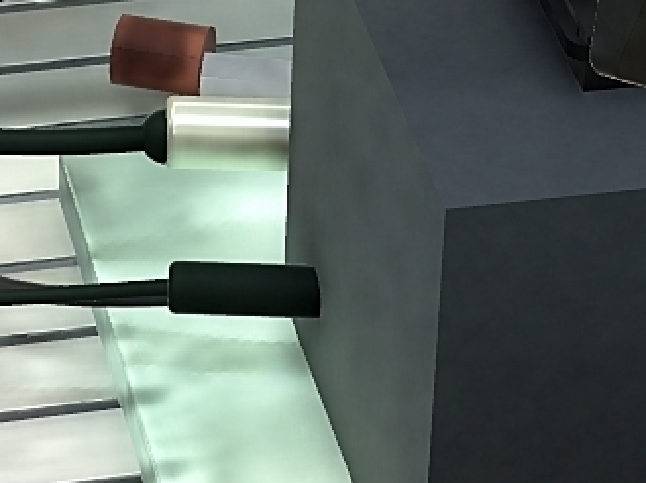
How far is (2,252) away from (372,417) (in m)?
0.16

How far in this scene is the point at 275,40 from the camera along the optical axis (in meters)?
1.21

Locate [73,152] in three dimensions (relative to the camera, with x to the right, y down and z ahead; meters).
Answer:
(-0.061, -0.022, 1.063)

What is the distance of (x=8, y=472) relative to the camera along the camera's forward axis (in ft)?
3.44

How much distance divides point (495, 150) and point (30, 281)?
0.19 meters

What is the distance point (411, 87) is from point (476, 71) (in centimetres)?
1.6

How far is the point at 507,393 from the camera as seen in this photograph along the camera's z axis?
0.94m

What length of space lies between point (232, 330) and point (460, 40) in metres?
0.15

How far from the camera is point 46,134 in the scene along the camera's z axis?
1062mm

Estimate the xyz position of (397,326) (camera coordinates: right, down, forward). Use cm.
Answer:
(1.7, 1.9, 96.0)

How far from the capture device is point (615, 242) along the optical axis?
91.9 cm

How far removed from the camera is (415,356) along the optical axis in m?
0.94

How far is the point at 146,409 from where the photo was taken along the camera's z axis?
1.05m

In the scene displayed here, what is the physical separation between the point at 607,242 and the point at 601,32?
0.43m

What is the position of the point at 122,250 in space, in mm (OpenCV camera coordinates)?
(-51, 2, 1101)

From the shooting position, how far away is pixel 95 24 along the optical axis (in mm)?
1211

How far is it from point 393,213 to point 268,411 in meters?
0.11

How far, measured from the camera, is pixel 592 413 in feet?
3.10
